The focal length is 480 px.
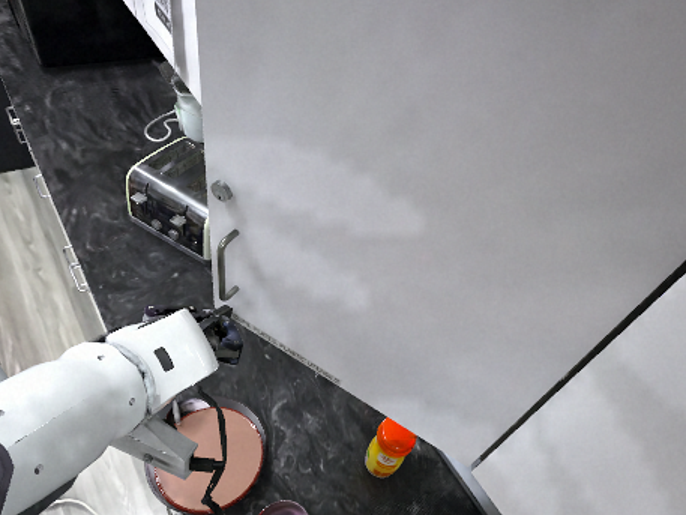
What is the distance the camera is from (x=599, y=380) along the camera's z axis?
36.6 cm

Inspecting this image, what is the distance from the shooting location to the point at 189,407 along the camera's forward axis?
1024 mm

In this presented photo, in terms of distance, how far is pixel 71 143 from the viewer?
1.517 meters

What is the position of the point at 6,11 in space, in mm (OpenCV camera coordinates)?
(-1280, -943, 1944)

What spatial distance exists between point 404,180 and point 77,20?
5.853 feet

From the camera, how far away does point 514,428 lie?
0.509 m

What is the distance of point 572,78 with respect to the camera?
260 mm

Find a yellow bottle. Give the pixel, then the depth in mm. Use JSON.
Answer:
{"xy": [374, 452], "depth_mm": 941}

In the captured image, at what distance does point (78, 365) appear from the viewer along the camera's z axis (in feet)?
1.273

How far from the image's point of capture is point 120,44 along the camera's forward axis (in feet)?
5.958

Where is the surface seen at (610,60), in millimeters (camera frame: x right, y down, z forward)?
(142, -105, 245)

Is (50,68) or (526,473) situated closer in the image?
(526,473)

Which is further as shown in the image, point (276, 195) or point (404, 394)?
point (404, 394)

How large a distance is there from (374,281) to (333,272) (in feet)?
0.155

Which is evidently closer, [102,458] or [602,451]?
[602,451]

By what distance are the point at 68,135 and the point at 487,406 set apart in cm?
153.5

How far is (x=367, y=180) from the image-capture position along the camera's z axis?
1.269ft

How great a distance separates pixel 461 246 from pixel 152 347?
0.278m
